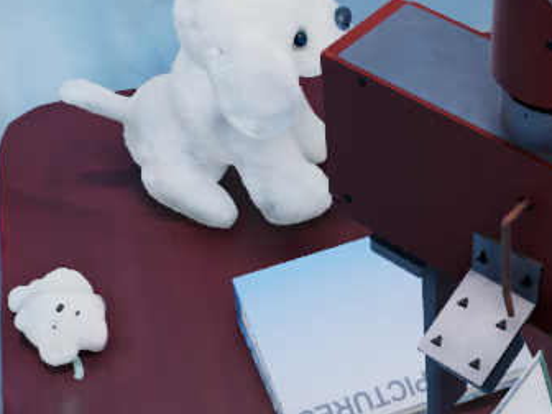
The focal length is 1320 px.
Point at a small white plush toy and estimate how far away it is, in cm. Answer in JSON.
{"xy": [59, 317], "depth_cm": 84.4}
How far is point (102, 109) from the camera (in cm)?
92.1
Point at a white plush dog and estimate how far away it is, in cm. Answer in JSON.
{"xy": [225, 117], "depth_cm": 84.8}
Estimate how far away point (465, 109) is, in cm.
42.5
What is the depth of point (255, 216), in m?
0.941
